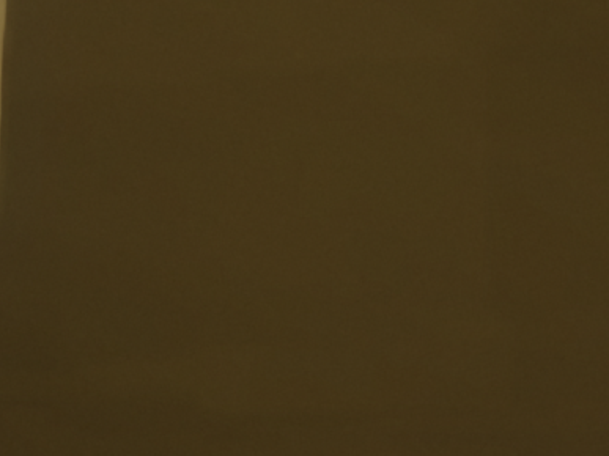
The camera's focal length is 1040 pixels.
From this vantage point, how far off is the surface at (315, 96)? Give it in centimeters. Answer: That's 8.0 cm.
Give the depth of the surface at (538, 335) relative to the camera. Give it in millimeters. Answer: Close to 80 mm.
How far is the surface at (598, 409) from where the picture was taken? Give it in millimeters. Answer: Somewhere near 80 mm.
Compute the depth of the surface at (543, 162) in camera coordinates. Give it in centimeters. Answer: It's 8.0 cm away.
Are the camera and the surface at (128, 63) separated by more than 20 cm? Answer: no
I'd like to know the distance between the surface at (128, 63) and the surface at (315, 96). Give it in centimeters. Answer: Somewhere around 1.5 cm.
